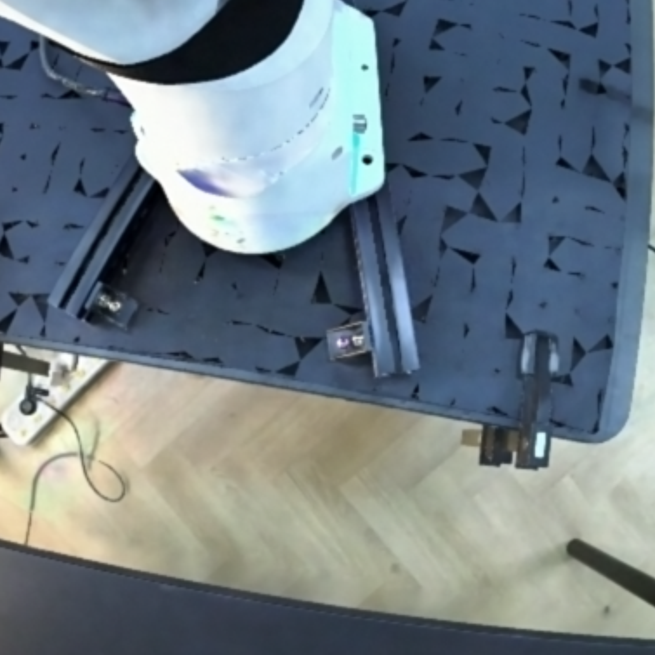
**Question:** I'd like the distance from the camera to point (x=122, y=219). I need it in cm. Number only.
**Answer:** 47.9

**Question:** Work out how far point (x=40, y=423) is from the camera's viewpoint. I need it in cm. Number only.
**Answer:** 118.0

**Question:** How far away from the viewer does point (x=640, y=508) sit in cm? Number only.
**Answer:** 119.3

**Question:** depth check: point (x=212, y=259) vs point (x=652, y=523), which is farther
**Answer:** point (x=652, y=523)

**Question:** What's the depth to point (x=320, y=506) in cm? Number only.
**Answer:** 119.8

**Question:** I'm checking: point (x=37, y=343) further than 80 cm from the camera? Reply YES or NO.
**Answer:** NO

